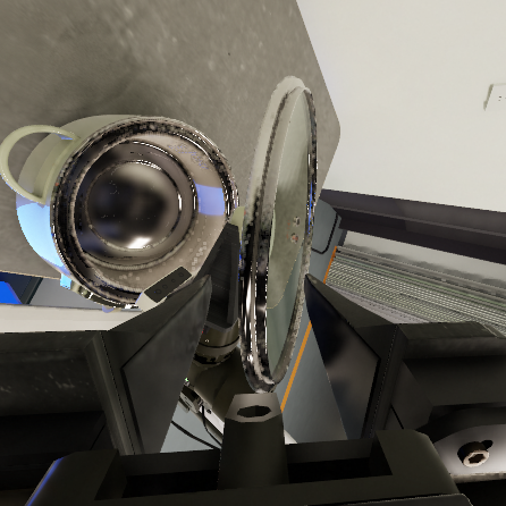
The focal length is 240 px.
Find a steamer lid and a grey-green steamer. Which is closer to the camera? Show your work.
Steamer lid: at (283, 142), depth: about 10.9 cm
Grey-green steamer: at (82, 210), depth: about 29.9 cm
Compare the depths: 10.9 < 29.9
Closer to the camera: steamer lid
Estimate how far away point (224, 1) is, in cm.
44.4
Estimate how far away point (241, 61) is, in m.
0.505
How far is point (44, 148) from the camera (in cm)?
24.9
